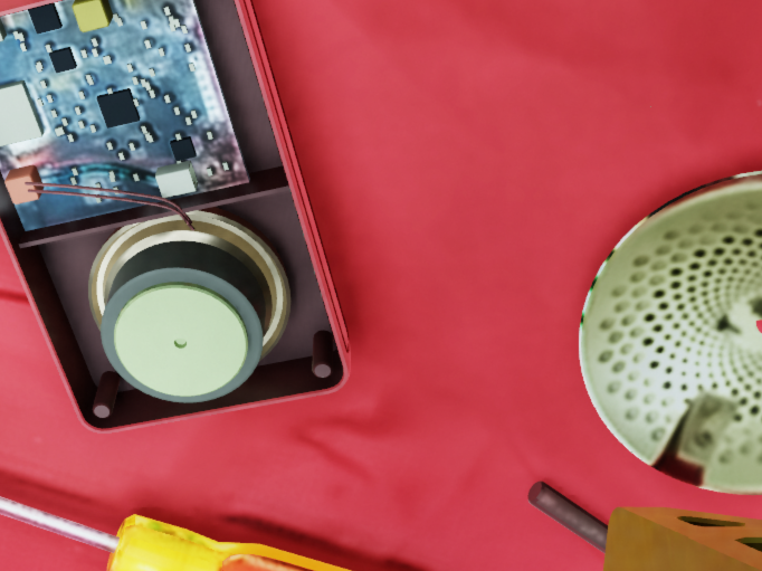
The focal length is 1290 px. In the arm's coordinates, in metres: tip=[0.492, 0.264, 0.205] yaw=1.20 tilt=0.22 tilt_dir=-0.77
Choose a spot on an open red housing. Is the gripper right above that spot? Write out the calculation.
Open red housing: pixel (126, 94)
Going straight down, the gripper lands at: (261, 83)
Offset right in the picture ≈ -0.029 m
Offset up in the picture ≈ -0.007 m
Picture right, in the arm's axes = (cos(yaw), sin(yaw)) = (cos(1.20), sin(1.20)) = (0.362, 0.932)
Picture up, in the arm's axes = (-sin(yaw), cos(yaw)) = (-0.932, 0.362)
Move = offset right * picture right + offset up * picture up = -0.029 * (0.362, 0.932) + (-0.007) * (-0.932, 0.362) = (-0.004, -0.030) m
New position = tip + move = (0.492, 0.264) + (-0.004, -0.030) = (0.488, 0.234) m
Length of the move = sqrt((-0.004)^2 + (-0.030)^2) = 0.030 m
Lined up (within 0.02 m)? 0.030 >= 0.02, so no
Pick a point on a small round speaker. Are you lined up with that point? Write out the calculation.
Small round speaker: pixel (199, 320)
Going straight down, the gripper lands at: (261, 83)
Offset right in the picture ≈ -0.013 m
Offset up in the picture ≈ -0.055 m
Picture right, in the arm's axes = (cos(yaw), sin(yaw)) = (cos(1.20), sin(1.20)) = (0.362, 0.932)
Picture up, in the arm's axes = (-sin(yaw), cos(yaw)) = (-0.932, 0.362)
Move = offset right * picture right + offset up * picture up = -0.013 * (0.362, 0.932) + (-0.055) * (-0.932, 0.362) = (0.047, -0.032) m
New position = tip + move = (0.492, 0.264) + (0.047, -0.032) = (0.539, 0.232) m
Length of the move = sqrt(0.047^2 + (-0.032)^2) = 0.057 m
Lined up (within 0.02 m)? 0.057 >= 0.02, so no
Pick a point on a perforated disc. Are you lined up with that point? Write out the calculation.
Perforated disc: pixel (750, 396)
Going straight down, the gripper lands at: (261, 83)
Offset right in the picture ≈ 0.120 m
Offset up in the picture ≈ -0.085 m
Picture right, in the arm's axes = (cos(yaw), sin(yaw)) = (cos(1.20), sin(1.20)) = (0.362, 0.932)
Picture up, in the arm's axes = (-sin(yaw), cos(yaw)) = (-0.932, 0.362)
Move = offset right * picture right + offset up * picture up = 0.120 * (0.362, 0.932) + (-0.085) * (-0.932, 0.362) = (0.123, 0.081) m
New position = tip + move = (0.492, 0.264) + (0.123, 0.081) = (0.615, 0.345) m
Length of the move = sqrt(0.123^2 + 0.081^2) = 0.147 m
Lined up (within 0.02 m)? 0.147 >= 0.02, so no
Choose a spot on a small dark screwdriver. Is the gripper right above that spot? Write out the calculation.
Small dark screwdriver: pixel (571, 519)
Going straight down, the gripper lands at: (261, 83)
Offset right in the picture ≈ 0.082 m
Offset up in the picture ≈ -0.126 m
Picture right, in the arm's axes = (cos(yaw), sin(yaw)) = (cos(1.20), sin(1.20)) = (0.362, 0.932)
Picture up, in the arm's axes = (-sin(yaw), cos(yaw)) = (-0.932, 0.362)
Move = offset right * picture right + offset up * picture up = 0.082 * (0.362, 0.932) + (-0.126) * (-0.932, 0.362) = (0.147, 0.031) m
New position = tip + move = (0.492, 0.264) + (0.147, 0.031) = (0.639, 0.295) m
Length of the move = sqrt(0.147^2 + 0.031^2) = 0.150 m
Lined up (within 0.02 m)? 0.150 >= 0.02, so no
